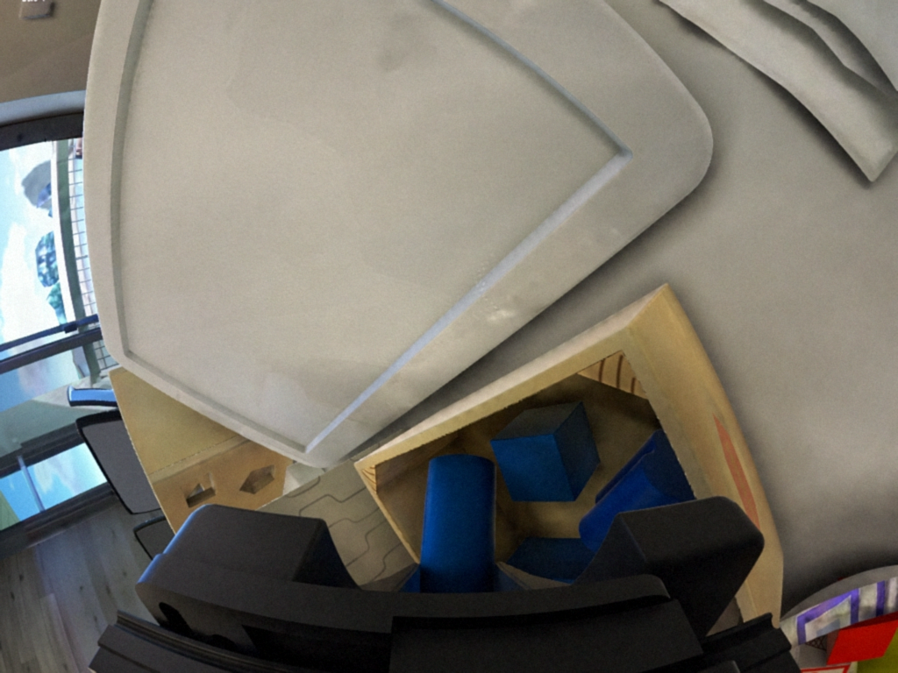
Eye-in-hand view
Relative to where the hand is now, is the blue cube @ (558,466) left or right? Right.
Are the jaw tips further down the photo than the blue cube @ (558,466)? Yes.
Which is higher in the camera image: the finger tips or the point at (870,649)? The finger tips.
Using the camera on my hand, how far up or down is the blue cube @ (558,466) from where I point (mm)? Up 45 millimeters.
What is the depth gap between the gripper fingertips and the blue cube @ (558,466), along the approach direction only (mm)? 9 millimeters.
